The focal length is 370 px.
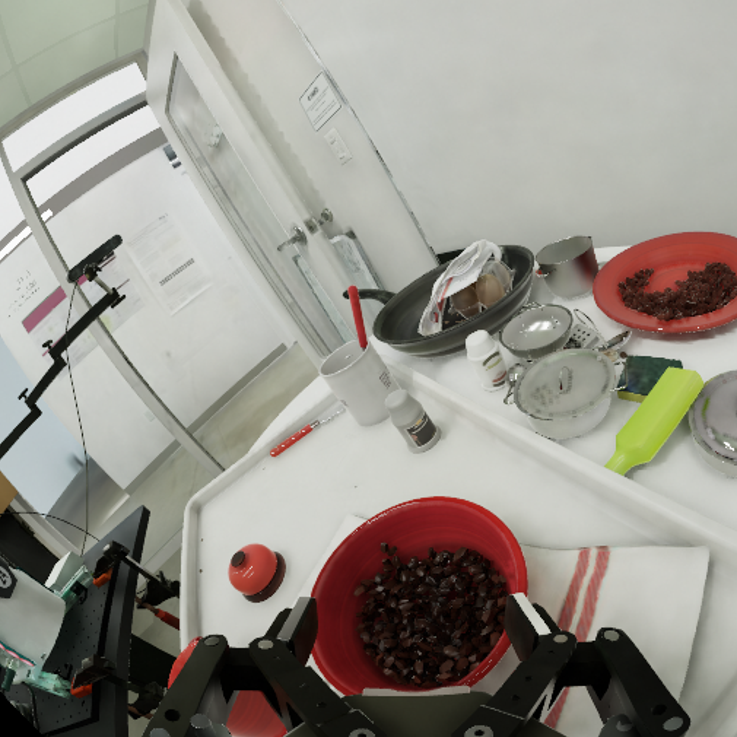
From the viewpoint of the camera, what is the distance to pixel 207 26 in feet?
3.038

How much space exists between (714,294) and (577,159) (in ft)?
1.365

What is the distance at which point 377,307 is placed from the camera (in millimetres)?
1492

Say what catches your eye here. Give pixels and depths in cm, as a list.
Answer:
- steel pan (727,463): 16.4 cm
- red plate (728,248): 30.0 cm
- red desk bell (250,569): 33.8 cm

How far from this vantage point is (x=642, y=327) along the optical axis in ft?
1.034

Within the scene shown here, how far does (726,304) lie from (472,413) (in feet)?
1.067

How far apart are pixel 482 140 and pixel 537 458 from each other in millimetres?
700

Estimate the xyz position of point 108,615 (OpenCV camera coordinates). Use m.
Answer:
(-0.369, 0.347, 0.340)

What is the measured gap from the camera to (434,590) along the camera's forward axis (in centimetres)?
24.7

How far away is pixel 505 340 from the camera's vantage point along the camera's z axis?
44.3 cm

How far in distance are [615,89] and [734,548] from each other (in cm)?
68.1

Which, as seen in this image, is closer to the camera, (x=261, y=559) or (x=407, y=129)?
(x=261, y=559)

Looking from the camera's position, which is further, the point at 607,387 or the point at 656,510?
the point at 607,387

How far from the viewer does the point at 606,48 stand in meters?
0.343

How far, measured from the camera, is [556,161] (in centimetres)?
58.1

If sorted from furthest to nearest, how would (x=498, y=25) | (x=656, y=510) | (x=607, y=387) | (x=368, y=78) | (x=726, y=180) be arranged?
(x=368, y=78) → (x=498, y=25) → (x=726, y=180) → (x=607, y=387) → (x=656, y=510)

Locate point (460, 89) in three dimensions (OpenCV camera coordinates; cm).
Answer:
(18.6, -59.7, 60.5)

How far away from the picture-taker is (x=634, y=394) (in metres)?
0.279
